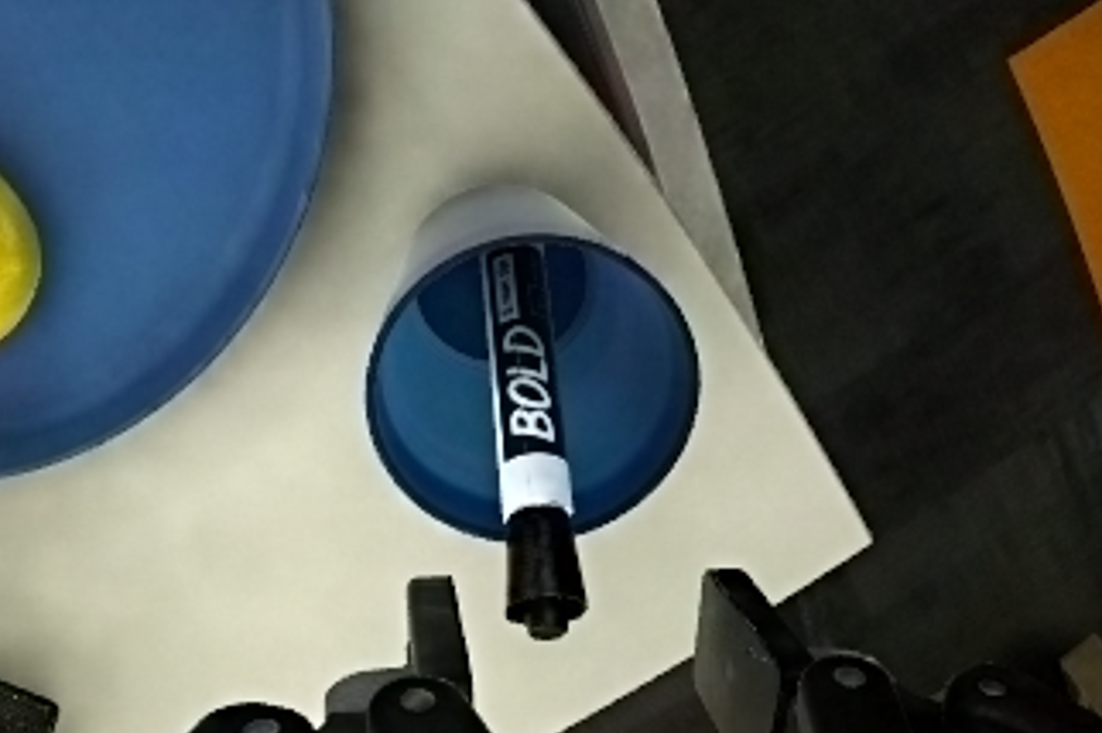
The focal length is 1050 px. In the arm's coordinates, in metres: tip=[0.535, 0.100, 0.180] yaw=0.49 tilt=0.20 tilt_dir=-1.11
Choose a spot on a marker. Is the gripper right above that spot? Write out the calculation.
Marker: pixel (525, 378)
Where the gripper would land: (516, 394)
Gap right in the image: about 0.002 m
Gap up in the image: about 0.002 m
Image right, in the arm's axes = (cos(yaw), sin(yaw)) = (cos(0.49), sin(0.49)) = (0.882, 0.471)
Image up, in the arm's axes = (-sin(yaw), cos(yaw)) = (-0.471, 0.882)
Move = gap right * image right + gap up * image up = 0.002 * (0.882, 0.471) + 0.002 * (-0.471, 0.882) = (0.001, 0.003) m
New position = tip + move = (0.535, 0.100) + (0.001, 0.003) = (0.536, 0.103) m
Length of the move = sqrt(0.001^2 + 0.003^2) = 0.003 m
Lined up (within 0.02 m)? 0.003 < 0.02, so yes
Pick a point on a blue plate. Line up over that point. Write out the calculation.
Blue plate: pixel (138, 56)
Where the gripper would land: (516, 394)
Gap right in the image: about -0.097 m
Gap up in the image: about 0.075 m
Image right, in the arm's axes = (cos(yaw), sin(yaw)) = (cos(0.49), sin(0.49)) = (0.882, 0.471)
Image up, in the arm's axes = (-sin(yaw), cos(yaw)) = (-0.471, 0.882)
Move = gap right * image right + gap up * image up = -0.097 * (0.882, 0.471) + 0.075 * (-0.471, 0.882) = (-0.121, 0.020) m
New position = tip + move = (0.535, 0.100) + (-0.121, 0.020) = (0.414, 0.120) m
Length of the move = sqrt((-0.121)^2 + 0.020^2) = 0.123 m
Lined up to begin with (within 0.02 m)? 0.123 >= 0.02, so no
